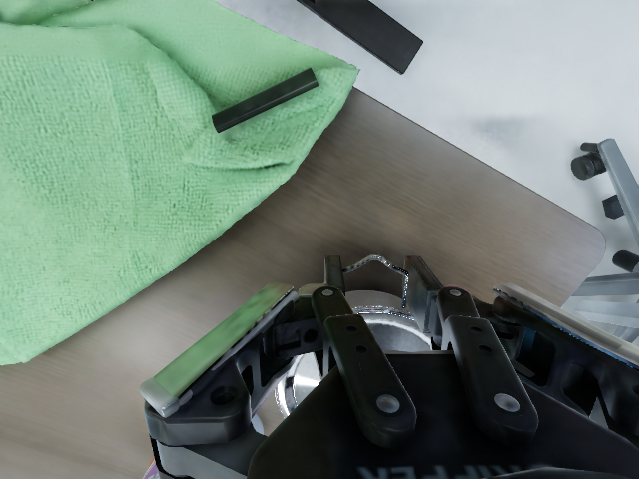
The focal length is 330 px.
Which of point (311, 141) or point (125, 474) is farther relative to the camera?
point (125, 474)

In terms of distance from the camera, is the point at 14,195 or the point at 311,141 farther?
the point at 14,195

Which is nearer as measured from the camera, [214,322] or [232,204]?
[232,204]

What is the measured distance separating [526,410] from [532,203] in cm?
14.0

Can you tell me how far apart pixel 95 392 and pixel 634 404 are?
27.0 centimetres

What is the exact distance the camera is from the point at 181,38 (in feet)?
0.481

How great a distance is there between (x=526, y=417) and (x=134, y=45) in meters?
0.185

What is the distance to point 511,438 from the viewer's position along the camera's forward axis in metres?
0.067

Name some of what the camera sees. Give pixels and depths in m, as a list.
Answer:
- silver pot (381, 299): 0.178 m

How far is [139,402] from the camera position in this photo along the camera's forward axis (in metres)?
0.223

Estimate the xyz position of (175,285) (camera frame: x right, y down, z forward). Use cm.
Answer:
(-8.4, 2.7, 19.4)

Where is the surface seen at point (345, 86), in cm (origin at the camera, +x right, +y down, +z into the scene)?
(1.2, -6.7, 14.6)

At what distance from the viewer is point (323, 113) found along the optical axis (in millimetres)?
143

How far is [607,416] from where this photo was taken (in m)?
0.083

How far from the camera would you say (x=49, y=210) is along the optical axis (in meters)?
0.170

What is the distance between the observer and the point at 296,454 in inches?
2.62

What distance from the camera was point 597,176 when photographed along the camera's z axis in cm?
87.4

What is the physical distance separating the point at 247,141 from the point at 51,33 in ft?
0.286
